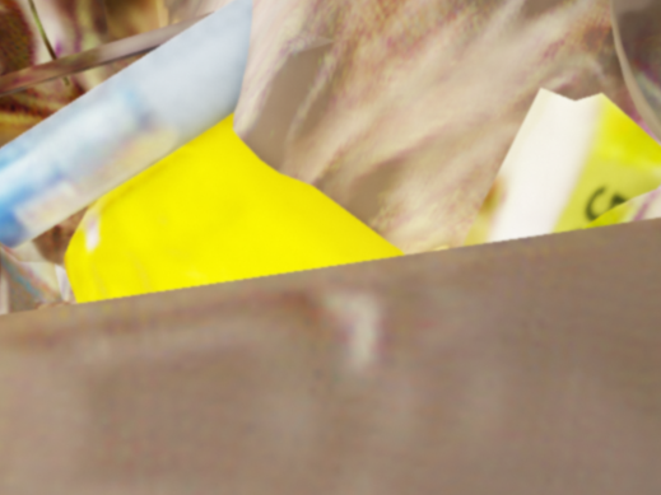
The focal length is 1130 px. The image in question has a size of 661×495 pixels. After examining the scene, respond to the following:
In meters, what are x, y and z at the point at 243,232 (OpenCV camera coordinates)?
(-0.038, -0.007, 0.493)

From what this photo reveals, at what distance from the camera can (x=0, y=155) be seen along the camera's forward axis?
0.48 meters

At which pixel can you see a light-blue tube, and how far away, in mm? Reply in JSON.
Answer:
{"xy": [153, 90], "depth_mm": 470}

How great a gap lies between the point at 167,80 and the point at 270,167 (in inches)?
2.24

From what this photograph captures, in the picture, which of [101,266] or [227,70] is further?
[101,266]

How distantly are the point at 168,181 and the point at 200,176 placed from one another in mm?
15

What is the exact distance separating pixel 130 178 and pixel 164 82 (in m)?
0.05

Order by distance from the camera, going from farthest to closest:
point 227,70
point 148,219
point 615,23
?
1. point 148,219
2. point 227,70
3. point 615,23

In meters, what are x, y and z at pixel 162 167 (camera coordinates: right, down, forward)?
(-0.074, -0.035, 0.495)

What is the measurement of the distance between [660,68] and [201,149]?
8.06 inches

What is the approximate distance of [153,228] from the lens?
500mm

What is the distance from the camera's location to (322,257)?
489 mm

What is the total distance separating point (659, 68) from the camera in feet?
1.21

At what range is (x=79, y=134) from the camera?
1.551 feet

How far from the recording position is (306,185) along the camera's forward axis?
48.5cm

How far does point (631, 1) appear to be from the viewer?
14.48 inches

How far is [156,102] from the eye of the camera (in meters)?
0.47
